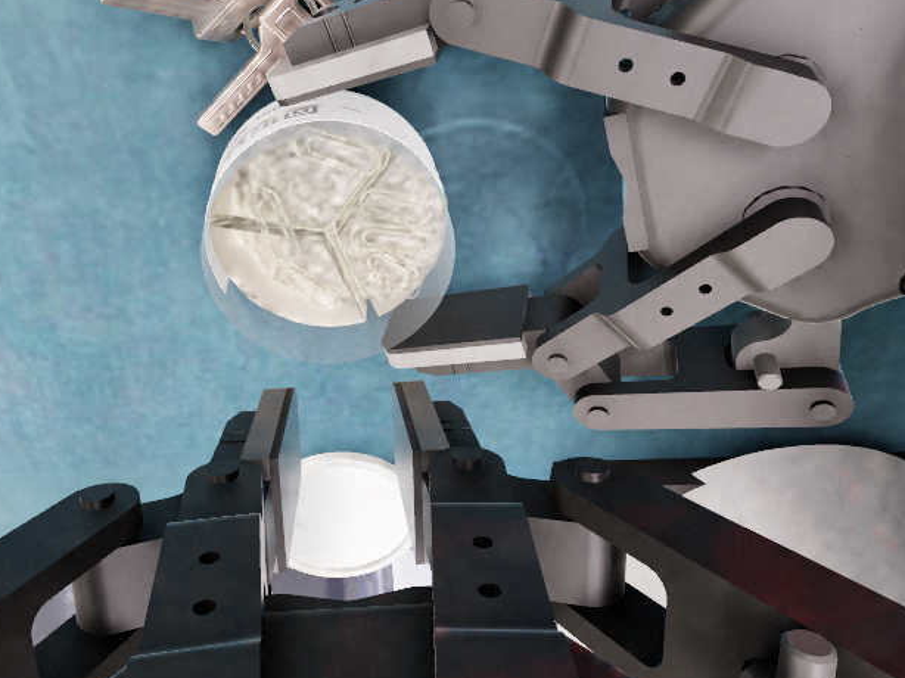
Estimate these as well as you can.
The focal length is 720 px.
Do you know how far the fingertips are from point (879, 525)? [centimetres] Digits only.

17.7

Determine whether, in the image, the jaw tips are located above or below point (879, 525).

above

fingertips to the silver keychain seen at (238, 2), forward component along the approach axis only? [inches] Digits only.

1.0

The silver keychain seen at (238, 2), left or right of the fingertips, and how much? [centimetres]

2.3 to the left

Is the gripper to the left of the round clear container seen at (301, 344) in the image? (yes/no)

no

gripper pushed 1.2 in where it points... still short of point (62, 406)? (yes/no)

yes

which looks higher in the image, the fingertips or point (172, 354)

point (172, 354)

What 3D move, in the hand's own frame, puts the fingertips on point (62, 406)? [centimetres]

8.8 to the left; 2.1 down; 7.1 forward

